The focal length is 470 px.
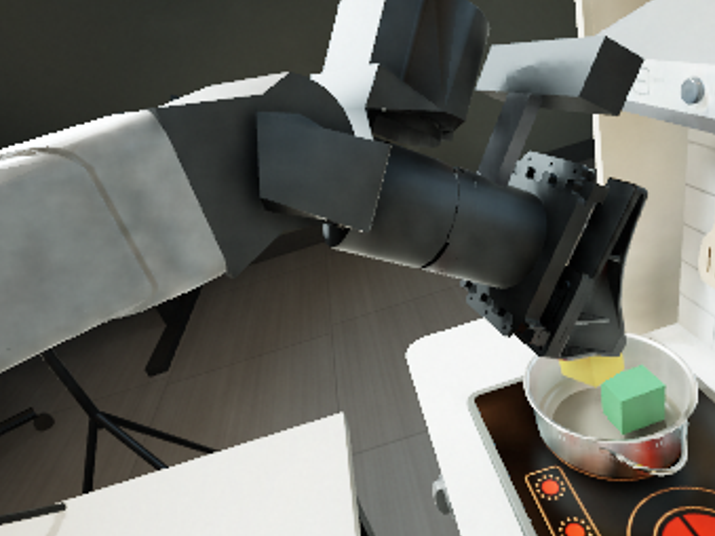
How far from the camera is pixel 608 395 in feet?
1.200

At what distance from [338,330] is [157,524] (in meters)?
1.072

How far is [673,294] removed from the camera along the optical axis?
439 millimetres

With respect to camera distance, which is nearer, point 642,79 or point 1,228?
point 1,228

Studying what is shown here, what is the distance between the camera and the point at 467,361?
1.648 ft

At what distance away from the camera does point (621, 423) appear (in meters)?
0.359

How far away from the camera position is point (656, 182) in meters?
0.386

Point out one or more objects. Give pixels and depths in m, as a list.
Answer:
- green block (638, 393): 0.349 m
- yellow block (574, 370): 0.311 m

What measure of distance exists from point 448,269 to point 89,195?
16.0cm

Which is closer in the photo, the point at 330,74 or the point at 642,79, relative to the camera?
the point at 330,74

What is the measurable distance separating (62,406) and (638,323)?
1926mm

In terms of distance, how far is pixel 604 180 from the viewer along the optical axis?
38.1cm

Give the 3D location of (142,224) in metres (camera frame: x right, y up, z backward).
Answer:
(-0.063, 0.013, -0.144)

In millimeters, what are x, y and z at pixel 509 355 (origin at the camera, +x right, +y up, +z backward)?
(162, -93, -491)

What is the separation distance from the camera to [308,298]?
192.1 centimetres

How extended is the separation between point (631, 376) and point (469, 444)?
0.146 m

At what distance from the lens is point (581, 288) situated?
235mm

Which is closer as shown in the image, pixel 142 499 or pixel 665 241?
pixel 665 241
